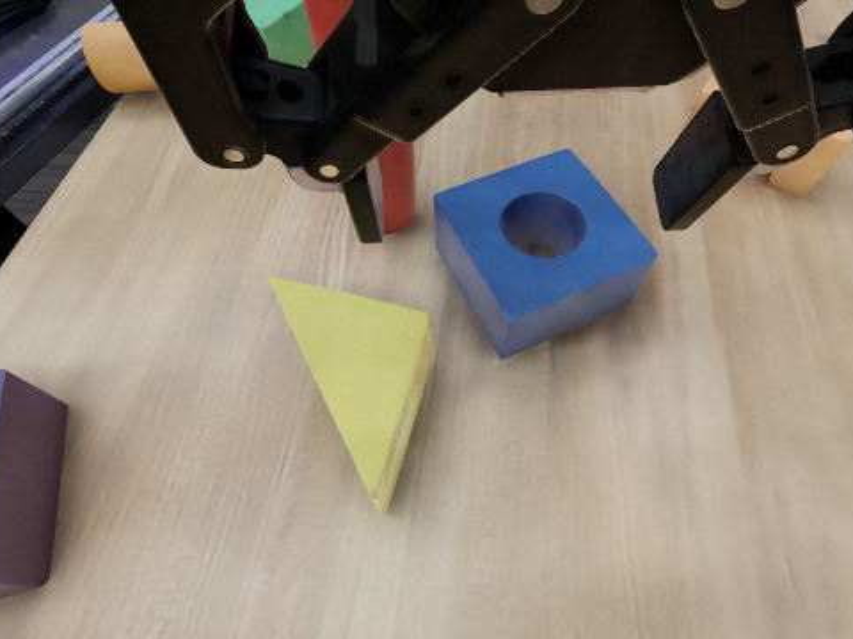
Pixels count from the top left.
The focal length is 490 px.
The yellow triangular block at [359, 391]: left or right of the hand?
Left.
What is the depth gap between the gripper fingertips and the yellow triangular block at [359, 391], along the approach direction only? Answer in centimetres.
3.0cm.
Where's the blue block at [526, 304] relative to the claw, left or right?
Right.
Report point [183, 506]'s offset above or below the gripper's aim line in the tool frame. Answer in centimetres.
Down: 9.2cm.
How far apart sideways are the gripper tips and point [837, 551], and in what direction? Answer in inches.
Right: 5.0in.
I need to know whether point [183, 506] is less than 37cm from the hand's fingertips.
Yep.
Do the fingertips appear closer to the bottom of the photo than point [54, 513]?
Nope.
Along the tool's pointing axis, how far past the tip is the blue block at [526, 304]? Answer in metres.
0.039m.
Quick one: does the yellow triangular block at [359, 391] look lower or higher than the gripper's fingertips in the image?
Lower.
